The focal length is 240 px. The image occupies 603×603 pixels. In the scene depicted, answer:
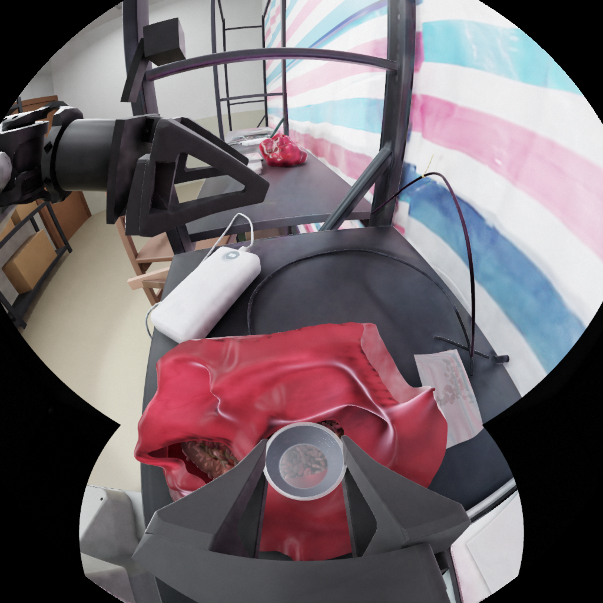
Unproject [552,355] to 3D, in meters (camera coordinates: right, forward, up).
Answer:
(0.264, 0.149, -0.057)

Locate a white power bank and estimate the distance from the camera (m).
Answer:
[186,305], 0.236 m

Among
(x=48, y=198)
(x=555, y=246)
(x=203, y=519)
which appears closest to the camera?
(x=203, y=519)

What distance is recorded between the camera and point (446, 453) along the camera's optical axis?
0.515 feet

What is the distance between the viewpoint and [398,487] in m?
0.053

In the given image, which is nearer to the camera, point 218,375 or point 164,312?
point 218,375

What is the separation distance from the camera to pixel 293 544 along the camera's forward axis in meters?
0.102

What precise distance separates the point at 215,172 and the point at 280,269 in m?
0.159

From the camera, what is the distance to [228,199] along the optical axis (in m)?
0.133

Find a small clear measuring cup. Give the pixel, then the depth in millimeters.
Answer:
[310, 465], 121 millimeters

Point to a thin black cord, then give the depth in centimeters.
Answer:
(343, 251), 35.1 centimeters

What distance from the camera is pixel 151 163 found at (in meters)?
0.088

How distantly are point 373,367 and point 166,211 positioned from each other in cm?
14.6

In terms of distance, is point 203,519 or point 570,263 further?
point 570,263

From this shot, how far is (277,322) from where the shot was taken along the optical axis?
0.265 m

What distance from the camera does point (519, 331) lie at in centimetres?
19.9

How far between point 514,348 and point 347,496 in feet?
0.874

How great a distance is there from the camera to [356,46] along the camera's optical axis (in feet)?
0.942

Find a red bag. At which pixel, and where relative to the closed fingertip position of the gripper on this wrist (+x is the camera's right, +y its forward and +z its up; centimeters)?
[283,155], offset (-5.9, 56.6, 54.4)

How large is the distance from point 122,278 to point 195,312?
5.758ft

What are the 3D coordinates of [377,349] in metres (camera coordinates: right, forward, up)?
(0.051, 0.154, -0.032)
